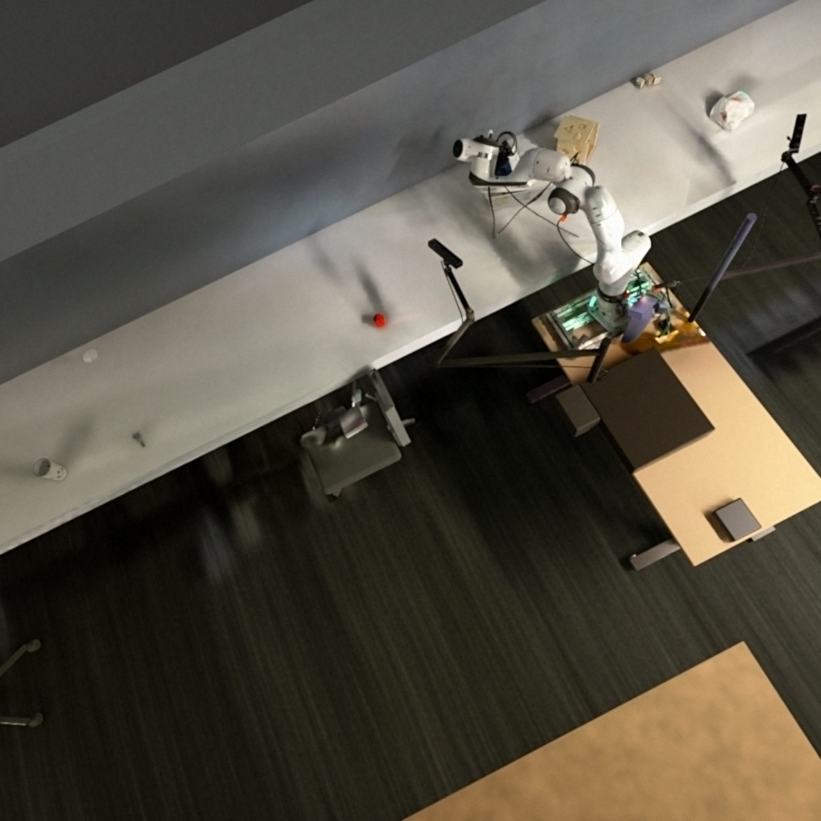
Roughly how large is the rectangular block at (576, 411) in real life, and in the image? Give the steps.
True size ≈ 19.4 cm
Endpoints: (563, 390), (588, 430)
Size in pixels = √((588 - 563)² + (430 - 390)²) = 47 px
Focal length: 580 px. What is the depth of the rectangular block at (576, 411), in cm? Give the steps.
Distance from the camera = focal length × true size / size in pixels = 580 × 19.4 / 47 = 239.4 cm
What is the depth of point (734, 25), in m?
2.867
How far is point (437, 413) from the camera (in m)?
3.558
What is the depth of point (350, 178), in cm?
262.8
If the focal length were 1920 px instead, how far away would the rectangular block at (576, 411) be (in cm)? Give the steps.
Distance from the camera = focal length × true size / size in pixels = 1920 × 19.4 / 47 = 792.5 cm
